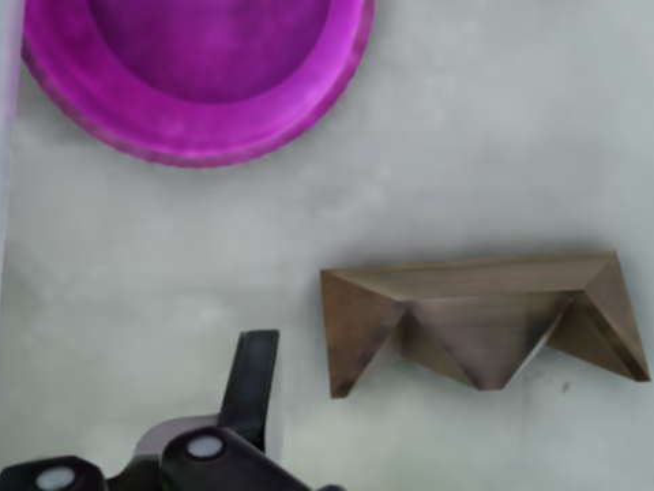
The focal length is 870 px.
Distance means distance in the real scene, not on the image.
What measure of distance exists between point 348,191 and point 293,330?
3.4 centimetres

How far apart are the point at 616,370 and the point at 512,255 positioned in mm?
32

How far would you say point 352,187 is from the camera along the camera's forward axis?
18.3cm

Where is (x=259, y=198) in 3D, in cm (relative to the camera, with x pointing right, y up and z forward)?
(-1.4, 1.0, 18.3)

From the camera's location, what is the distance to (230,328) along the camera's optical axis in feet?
0.63

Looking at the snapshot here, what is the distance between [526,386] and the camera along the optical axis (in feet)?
0.65

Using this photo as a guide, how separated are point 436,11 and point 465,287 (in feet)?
0.18

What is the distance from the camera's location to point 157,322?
19.2cm

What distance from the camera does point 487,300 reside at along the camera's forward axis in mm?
168

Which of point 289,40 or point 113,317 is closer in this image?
point 289,40

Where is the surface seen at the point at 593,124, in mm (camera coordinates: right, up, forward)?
(55, 25, 180)

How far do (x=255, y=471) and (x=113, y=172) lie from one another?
0.297ft

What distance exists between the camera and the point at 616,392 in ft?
0.65

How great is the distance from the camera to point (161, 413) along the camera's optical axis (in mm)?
199

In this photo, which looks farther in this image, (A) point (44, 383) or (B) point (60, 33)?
(A) point (44, 383)

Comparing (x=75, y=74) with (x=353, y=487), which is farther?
(x=353, y=487)

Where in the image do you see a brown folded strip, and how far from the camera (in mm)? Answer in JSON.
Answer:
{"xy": [566, 296], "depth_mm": 168}

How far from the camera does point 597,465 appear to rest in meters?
0.20
